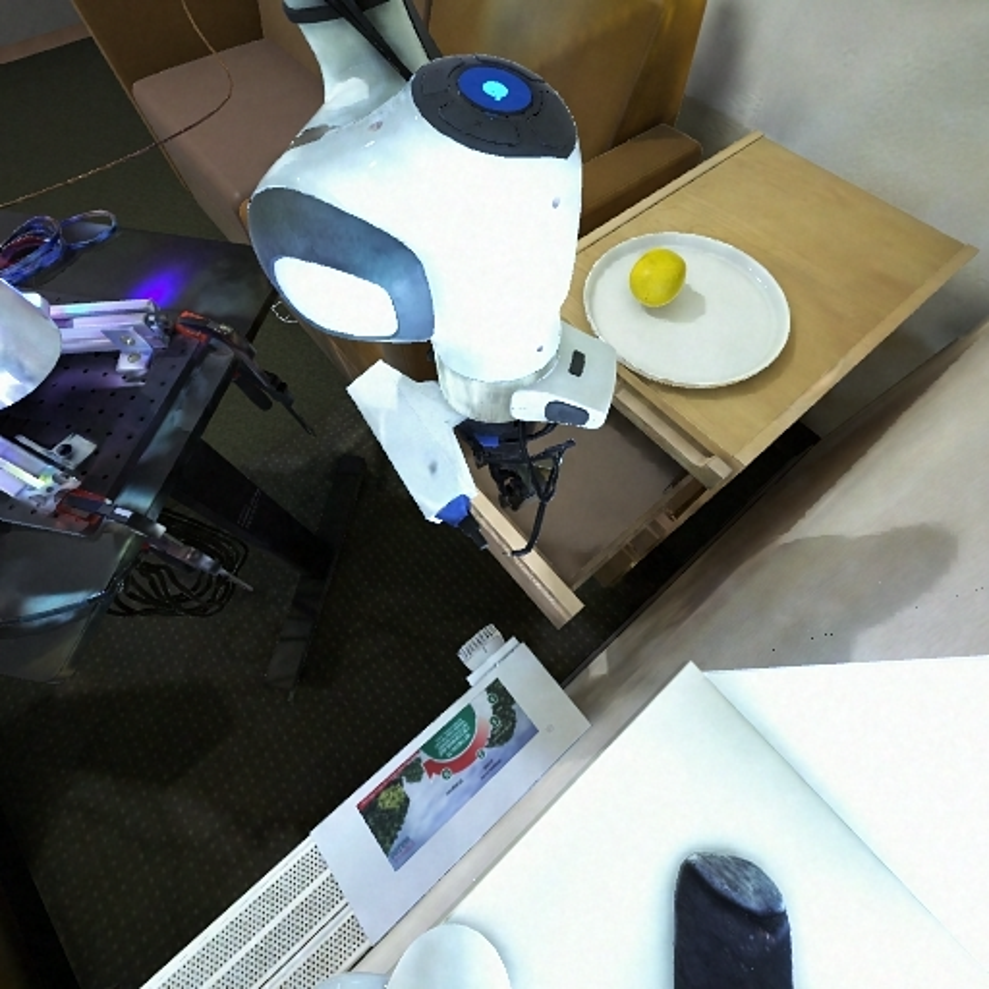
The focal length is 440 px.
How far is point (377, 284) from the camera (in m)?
0.217
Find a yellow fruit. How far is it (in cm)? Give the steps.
Location: (657, 286)
Edges: (633, 265), (681, 289)
Span in pixels = √((681 - 633)² + (289 - 265)²) = 54 px
Real span ≈ 6.8 cm
Distance from the camera = focal length · real span / span in pixels = 440 · 6.8 / 54 = 55.4 cm
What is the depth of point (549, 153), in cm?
17.9
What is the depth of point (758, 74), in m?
0.858
